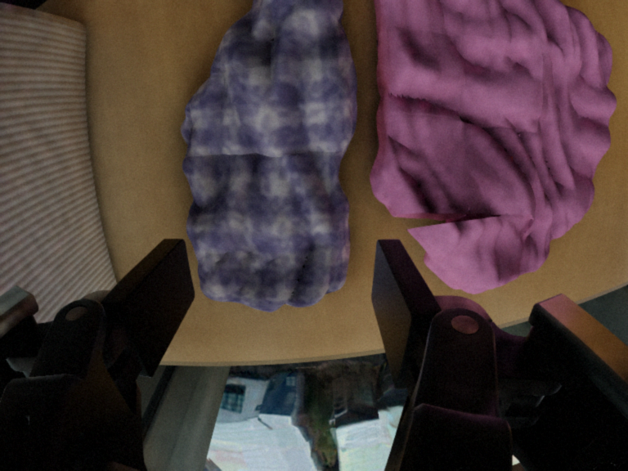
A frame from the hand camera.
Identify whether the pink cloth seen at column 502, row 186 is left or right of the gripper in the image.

right

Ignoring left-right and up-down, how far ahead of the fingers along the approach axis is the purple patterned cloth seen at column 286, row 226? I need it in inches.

4.5

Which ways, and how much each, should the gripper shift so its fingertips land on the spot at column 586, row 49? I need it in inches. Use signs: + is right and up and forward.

9.3, 5.2, 4.2

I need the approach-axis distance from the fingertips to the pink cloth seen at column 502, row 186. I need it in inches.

3.5

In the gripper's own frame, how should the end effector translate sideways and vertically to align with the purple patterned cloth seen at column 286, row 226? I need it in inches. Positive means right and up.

-0.3, -1.2

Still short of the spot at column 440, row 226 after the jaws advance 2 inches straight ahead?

yes

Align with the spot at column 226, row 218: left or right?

left

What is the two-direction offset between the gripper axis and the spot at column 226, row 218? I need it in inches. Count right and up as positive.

-2.0, -0.9

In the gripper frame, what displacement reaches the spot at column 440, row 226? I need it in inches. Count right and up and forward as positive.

3.4, -0.6, 3.0

